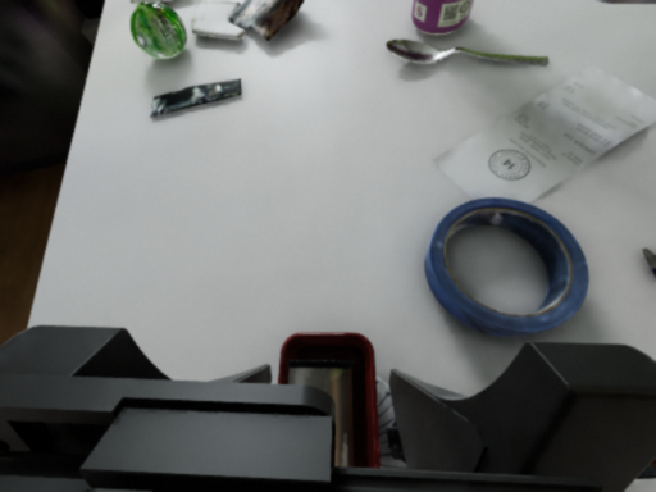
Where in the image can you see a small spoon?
(404, 49)

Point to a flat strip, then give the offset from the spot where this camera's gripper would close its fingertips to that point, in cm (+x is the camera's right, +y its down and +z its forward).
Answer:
[159,106], offset (-19.8, -23.2, 17.4)

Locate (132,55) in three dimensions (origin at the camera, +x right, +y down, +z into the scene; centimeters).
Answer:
(-27.1, -26.3, 38.9)

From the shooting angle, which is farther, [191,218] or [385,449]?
[191,218]

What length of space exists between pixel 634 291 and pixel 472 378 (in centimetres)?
12.7

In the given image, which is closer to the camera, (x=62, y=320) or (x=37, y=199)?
(x=62, y=320)

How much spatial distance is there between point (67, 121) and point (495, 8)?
155.2 centimetres

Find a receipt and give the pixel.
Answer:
(551, 154)

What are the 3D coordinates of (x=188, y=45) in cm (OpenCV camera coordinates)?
(-18.9, -27.2, 38.2)

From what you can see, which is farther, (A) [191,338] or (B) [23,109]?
(B) [23,109]

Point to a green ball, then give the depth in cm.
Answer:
(167, 42), 34.4 cm

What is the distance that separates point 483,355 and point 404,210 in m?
0.120

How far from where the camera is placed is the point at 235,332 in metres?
0.212

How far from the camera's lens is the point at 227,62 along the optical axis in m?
0.355

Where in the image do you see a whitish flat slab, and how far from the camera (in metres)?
(218, 22), 0.379 metres

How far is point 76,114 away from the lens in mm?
1153

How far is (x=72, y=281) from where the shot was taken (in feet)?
0.819

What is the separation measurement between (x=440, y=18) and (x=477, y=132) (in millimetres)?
148

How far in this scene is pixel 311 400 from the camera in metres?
0.039

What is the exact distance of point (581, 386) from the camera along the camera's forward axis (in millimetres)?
42

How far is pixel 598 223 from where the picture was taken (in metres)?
0.211

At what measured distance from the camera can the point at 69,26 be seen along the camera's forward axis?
0.999 meters
